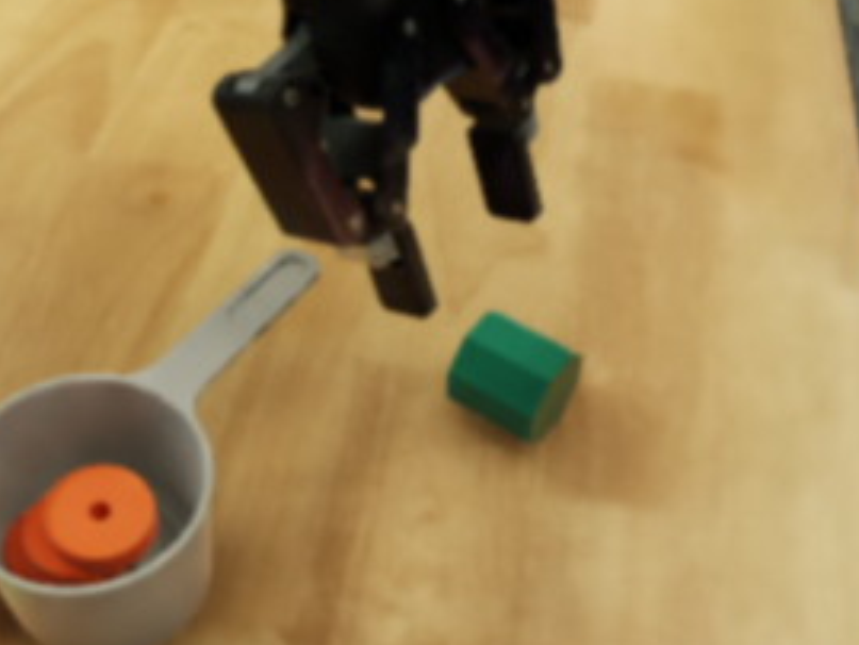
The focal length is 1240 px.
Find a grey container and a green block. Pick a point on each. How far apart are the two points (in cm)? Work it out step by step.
Grey container: pixel (68, 426), depth ≈ 41.4 cm
Green block: pixel (515, 391), depth ≈ 45.0 cm
Difference in the image plane ≈ 15.7 cm
Depth difference = 45.0 - 41.4 = 3.6 cm
Total distance = √(difference in the image plane² + depth difference²) = √(15.7² + 3.6²) = 16.1 cm
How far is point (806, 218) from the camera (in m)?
0.580
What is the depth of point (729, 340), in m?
0.519
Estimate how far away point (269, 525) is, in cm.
43.6
